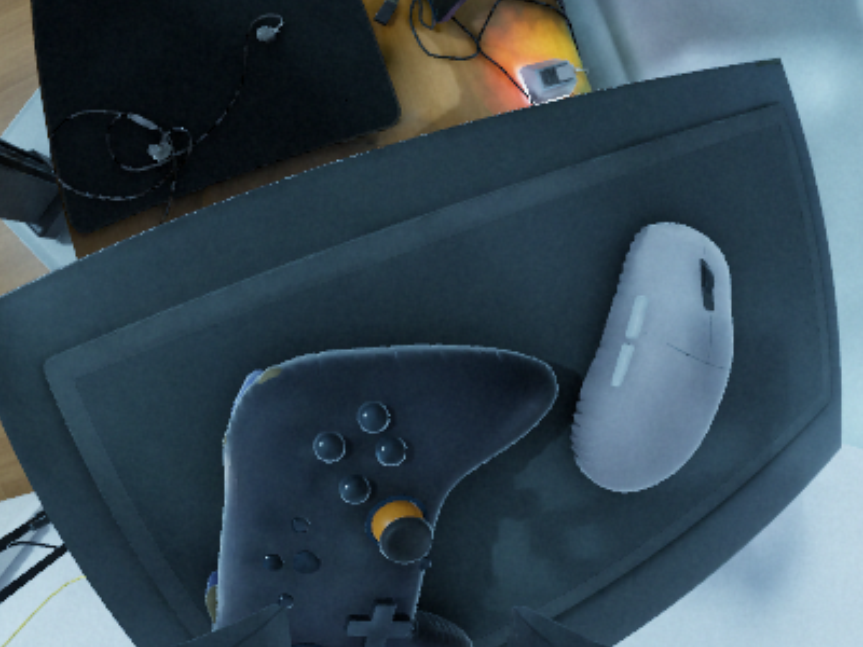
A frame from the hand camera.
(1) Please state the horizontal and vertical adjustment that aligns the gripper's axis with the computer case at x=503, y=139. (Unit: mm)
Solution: Move 39 mm to the right and 130 mm up.
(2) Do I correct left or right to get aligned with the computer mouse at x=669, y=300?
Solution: That's right.
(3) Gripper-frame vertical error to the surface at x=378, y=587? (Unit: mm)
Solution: The gripper's vertical error to the surface at x=378, y=587, expressed in its own frame, is 21 mm down.
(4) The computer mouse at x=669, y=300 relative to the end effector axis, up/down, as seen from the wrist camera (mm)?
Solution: The computer mouse at x=669, y=300 is 67 mm up.
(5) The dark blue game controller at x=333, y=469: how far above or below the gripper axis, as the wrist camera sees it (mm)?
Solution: Shift 22 mm up to line up.
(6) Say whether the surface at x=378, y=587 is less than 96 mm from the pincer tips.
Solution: Yes.
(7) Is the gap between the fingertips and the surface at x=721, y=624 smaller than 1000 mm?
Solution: Yes.
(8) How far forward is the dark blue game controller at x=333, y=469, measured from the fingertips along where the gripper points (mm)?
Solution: 45 mm ahead.
